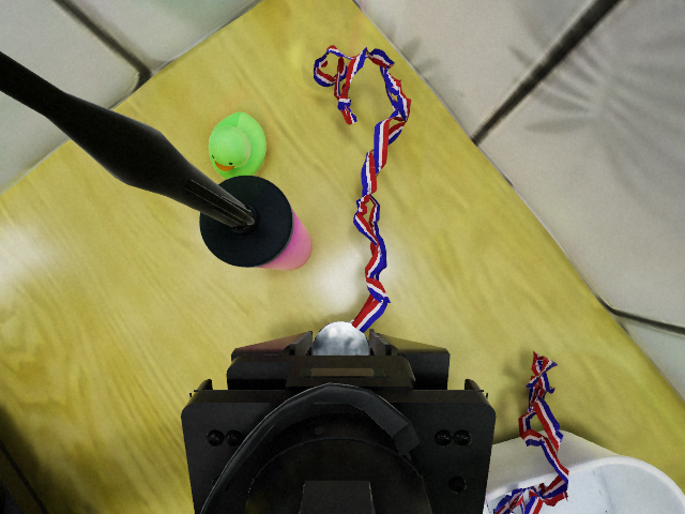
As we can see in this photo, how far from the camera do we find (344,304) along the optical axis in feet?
0.914

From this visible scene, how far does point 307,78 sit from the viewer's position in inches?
11.46

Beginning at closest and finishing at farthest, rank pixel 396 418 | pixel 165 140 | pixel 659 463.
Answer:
pixel 165 140 → pixel 396 418 → pixel 659 463

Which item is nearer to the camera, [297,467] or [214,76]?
[297,467]

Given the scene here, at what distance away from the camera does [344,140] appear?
288 mm

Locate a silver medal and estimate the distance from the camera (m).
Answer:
(379,299), 0.200 m

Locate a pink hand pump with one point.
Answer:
[242,230]

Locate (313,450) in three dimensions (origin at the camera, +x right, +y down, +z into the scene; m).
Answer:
(-0.008, 0.055, 0.092)

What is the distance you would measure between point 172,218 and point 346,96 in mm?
177

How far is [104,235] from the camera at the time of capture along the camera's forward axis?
28.1 cm

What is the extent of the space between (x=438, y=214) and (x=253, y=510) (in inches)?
9.78

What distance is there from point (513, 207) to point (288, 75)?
0.231 m

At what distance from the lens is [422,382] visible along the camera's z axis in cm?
13.2

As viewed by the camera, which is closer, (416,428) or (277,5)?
(416,428)

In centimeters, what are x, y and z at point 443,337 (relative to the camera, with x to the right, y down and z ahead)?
(8.6, 6.9, 27.7)

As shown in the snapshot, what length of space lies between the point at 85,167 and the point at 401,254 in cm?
28.7

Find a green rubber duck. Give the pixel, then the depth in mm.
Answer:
(243, 155), 252 mm

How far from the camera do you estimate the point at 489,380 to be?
10.84 inches

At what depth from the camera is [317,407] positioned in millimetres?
104

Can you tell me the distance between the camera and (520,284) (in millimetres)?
281
